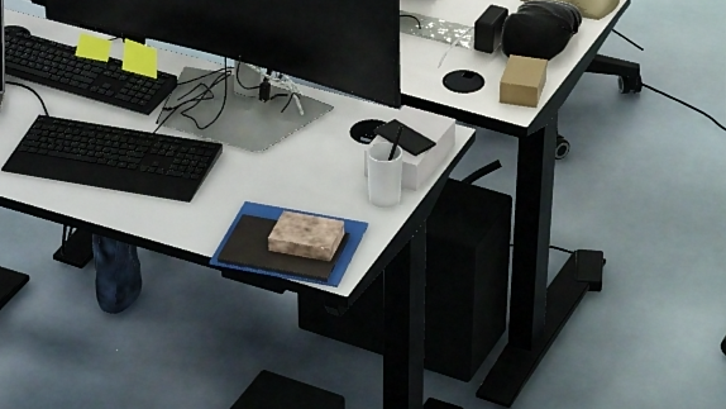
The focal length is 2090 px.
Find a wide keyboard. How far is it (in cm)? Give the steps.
Position in the image: (191, 165)
Endpoints: (18, 142), (208, 173)
Span in pixels = sqrt((208 - 18)^2 + (173 - 142)^2) = 193 px
Actual span ≈ 39.8 cm
Depth = focal length * actual span / span in pixels = 2090 * 39.8 / 193 = 431.0 cm
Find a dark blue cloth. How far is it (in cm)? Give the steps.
Position in the image: (115, 266)
Endpoints: (96, 274), (140, 271)
Span in pixels = sqrt((140 - 96)^2 + (274 - 271)^2) = 44 px
Actual span ≈ 11.1 cm
Depth = focal length * actual span / span in pixels = 2090 * 11.1 / 44 = 527.2 cm
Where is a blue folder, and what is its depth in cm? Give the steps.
Position in the image: (271, 213)
Endpoints: (226, 232), (353, 255)
Span in pixels = sqrt((353 - 226)^2 + (255 - 232)^2) = 129 px
Actual span ≈ 25.2 cm
Depth = focal length * actual span / span in pixels = 2090 * 25.2 / 129 = 408.3 cm
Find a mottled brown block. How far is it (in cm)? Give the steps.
Position in the image: (287, 234)
Endpoints: (273, 230), (340, 241)
Span in pixels = sqrt((340 - 273)^2 + (241 - 230)^2) = 68 px
Actual span ≈ 12.7 cm
Depth = focal length * actual span / span in pixels = 2090 * 12.7 / 68 = 390.3 cm
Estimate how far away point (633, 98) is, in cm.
582.3
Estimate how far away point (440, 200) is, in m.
4.736
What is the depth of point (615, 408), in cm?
477.0
